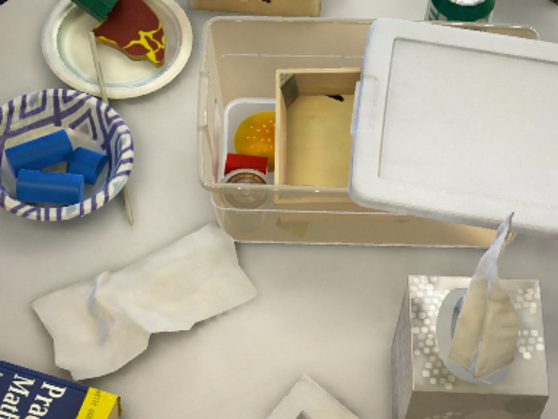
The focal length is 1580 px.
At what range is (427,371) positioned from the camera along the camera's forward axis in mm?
1281

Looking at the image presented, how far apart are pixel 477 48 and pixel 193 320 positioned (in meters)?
0.364

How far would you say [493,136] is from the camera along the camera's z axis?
1425mm

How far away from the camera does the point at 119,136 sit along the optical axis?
4.956 feet

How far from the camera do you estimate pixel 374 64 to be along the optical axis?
144.9cm

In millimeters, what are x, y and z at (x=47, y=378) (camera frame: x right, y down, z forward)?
(-199, 145, 1358)

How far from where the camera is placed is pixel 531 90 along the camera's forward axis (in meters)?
1.454

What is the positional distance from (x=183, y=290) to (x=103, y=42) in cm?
30.0

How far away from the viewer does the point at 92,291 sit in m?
1.447

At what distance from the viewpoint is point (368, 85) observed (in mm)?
1438

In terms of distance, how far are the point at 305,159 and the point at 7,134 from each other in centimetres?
29.0

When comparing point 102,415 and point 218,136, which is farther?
point 218,136

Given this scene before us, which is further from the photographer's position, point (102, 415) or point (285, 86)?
point (285, 86)

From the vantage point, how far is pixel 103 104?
153.0cm

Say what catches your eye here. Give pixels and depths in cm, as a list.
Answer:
- white paper napkin (182, 274): 146.8 cm
- blue block (37, 156): 150.4 cm
- white bin lid (414, 136): 141.7 cm

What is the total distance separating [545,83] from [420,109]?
124 mm

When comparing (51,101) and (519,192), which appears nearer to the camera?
(519,192)

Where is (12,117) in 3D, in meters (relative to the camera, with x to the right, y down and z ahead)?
(-0.257, -0.089, 1.527)
